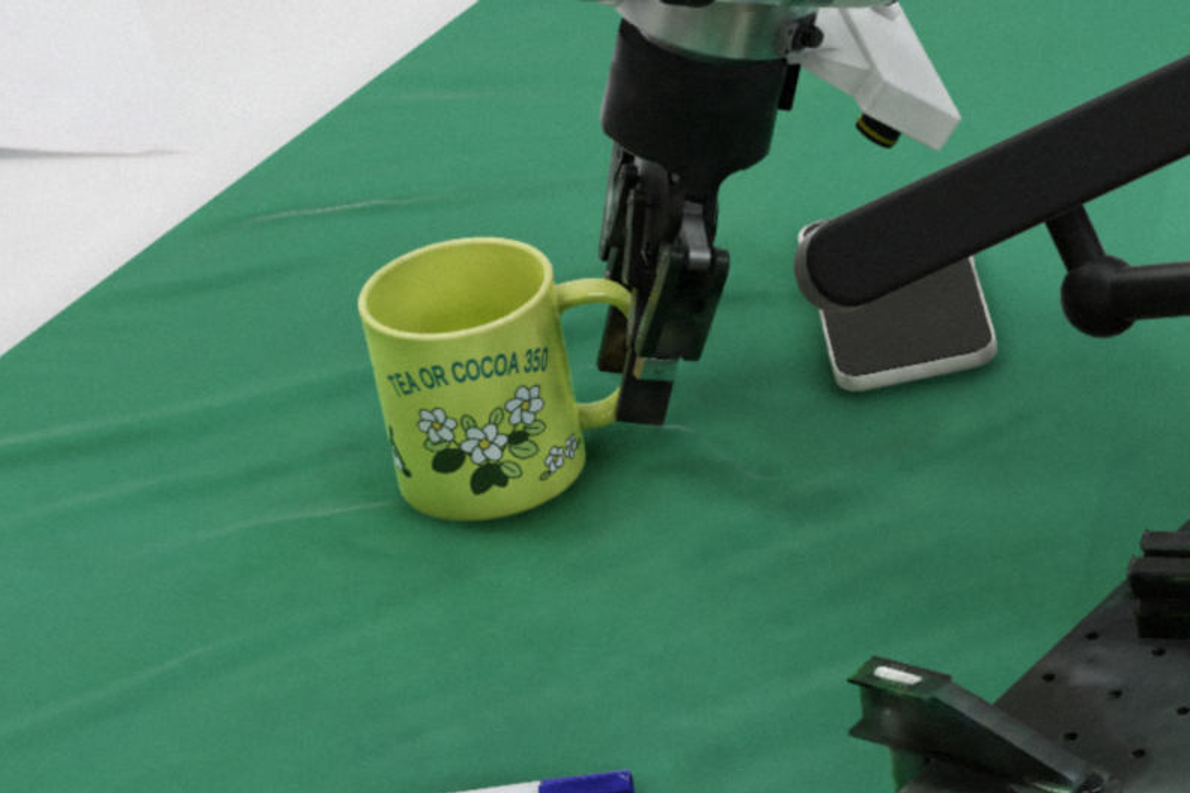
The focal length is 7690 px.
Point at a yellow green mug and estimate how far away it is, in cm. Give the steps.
Location: (501, 390)
Endpoints: (480, 238), (541, 503)
Apparent span = √((541 - 480)² + (503 - 238)²) = 272 px
Physical span ≈ 12.1 cm
Depth = focal length × physical span / apparent span = 7690 × 12.1 / 272 = 342.1 cm
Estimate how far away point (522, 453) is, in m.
3.334
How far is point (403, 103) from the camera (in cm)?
369.3
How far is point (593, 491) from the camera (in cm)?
335.3
